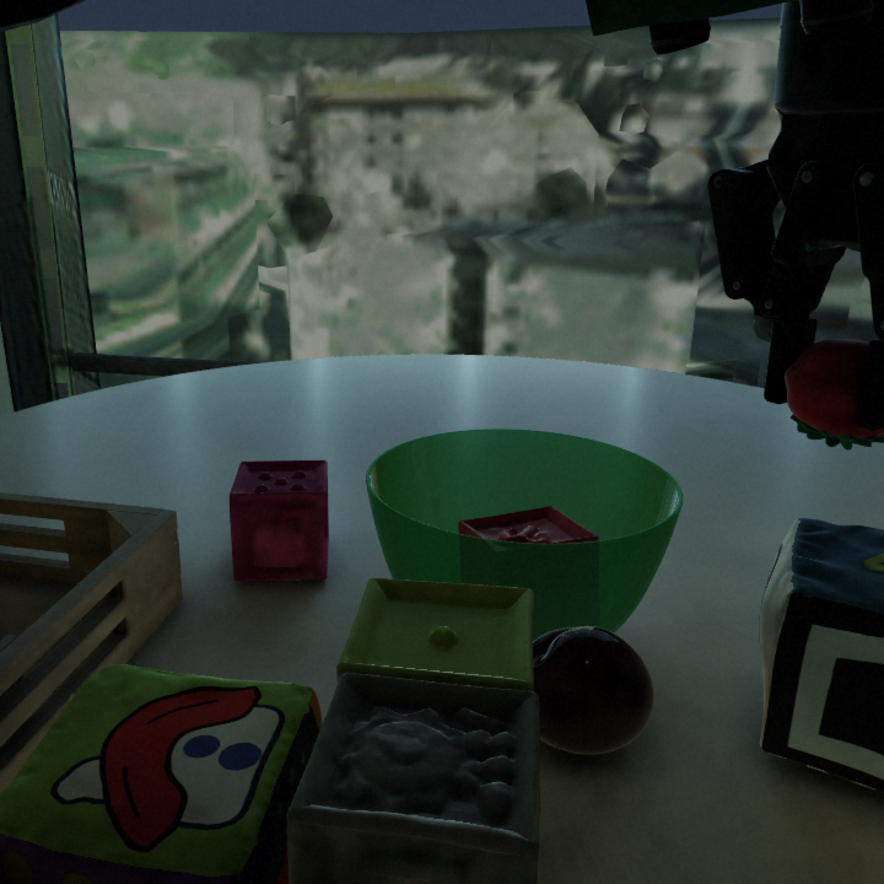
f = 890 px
[request] How wide is the magenta toy block seen at <292, 508>, for grasping purposes (millimeters)? Write numbers in words.
[reply] Fifty-six millimetres.
[request] Which has the larger distance to the camera, the toy block seen at <431, 615> or the small red fruit seen at <836, 372>?
[reply] The small red fruit.
